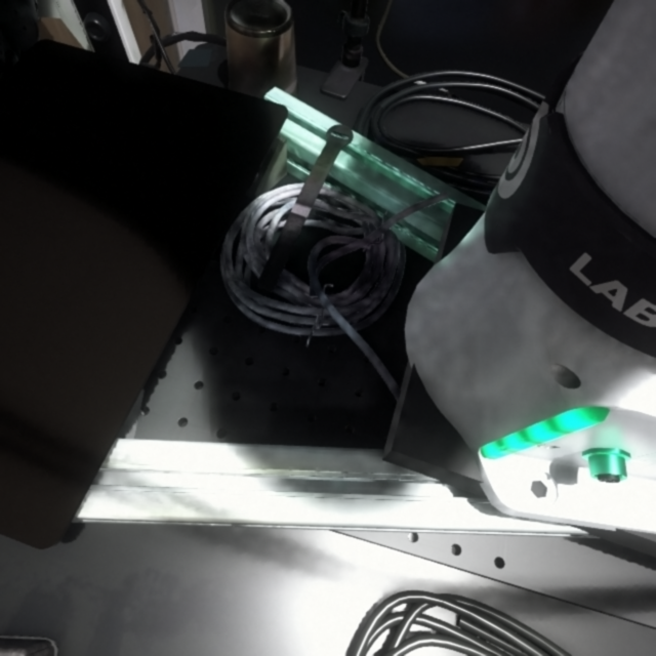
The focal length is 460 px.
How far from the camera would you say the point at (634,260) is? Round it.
12 cm

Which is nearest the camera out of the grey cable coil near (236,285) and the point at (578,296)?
the point at (578,296)

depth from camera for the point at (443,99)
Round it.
45 cm

